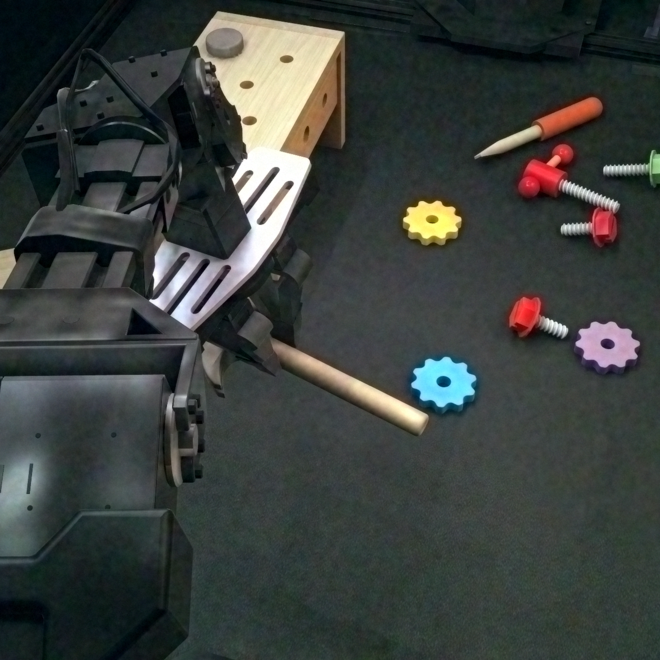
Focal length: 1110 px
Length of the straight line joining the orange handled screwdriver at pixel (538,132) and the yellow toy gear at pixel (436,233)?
17.7 cm.

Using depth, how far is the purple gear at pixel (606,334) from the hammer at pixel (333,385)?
30.9 cm.

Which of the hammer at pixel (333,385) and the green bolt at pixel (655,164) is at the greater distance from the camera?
The green bolt.

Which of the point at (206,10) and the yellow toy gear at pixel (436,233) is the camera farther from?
The point at (206,10).

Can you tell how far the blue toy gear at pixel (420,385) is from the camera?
89.0 cm.

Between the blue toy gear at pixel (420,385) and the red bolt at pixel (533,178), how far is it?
26.6 cm.

